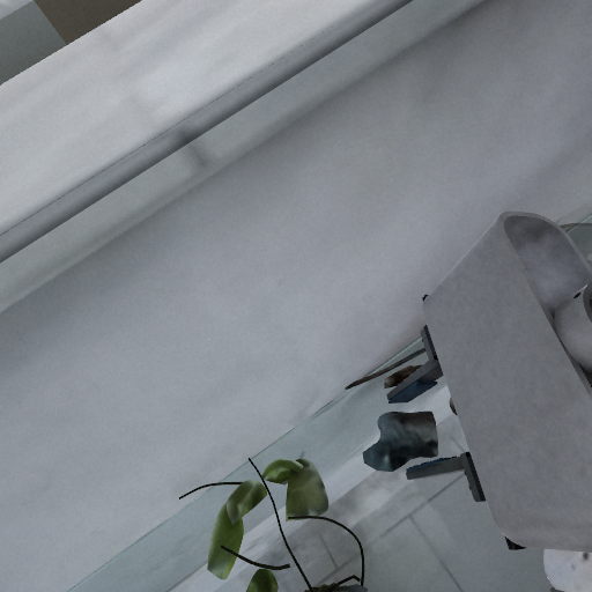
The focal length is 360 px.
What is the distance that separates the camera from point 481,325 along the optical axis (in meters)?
0.205

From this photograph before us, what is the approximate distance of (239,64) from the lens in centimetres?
11.8

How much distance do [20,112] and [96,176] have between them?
0.074m

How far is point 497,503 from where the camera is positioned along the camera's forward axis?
191 millimetres

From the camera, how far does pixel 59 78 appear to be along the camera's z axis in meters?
0.151

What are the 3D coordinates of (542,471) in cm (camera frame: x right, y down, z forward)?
(11.4, 8.1, 16.5)

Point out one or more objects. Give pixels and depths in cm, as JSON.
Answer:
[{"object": "small plant", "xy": [227, 527], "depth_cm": 31.8}, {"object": "irregular grey scrap", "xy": [400, 429], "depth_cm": 32.8}]

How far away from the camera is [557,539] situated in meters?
0.162

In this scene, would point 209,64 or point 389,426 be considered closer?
point 209,64

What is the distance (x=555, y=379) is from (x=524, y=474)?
0.052 metres

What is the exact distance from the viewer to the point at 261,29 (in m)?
0.125

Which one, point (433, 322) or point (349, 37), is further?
point (433, 322)

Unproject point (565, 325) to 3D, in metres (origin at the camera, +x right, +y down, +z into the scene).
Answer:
(0.119, 0.013, 0.158)

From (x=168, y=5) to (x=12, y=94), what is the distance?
7.9 cm

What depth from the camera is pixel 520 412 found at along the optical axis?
0.583ft

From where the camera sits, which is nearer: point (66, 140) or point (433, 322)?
point (66, 140)

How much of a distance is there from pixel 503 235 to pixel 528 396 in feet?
0.272

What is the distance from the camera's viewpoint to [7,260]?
0.103m
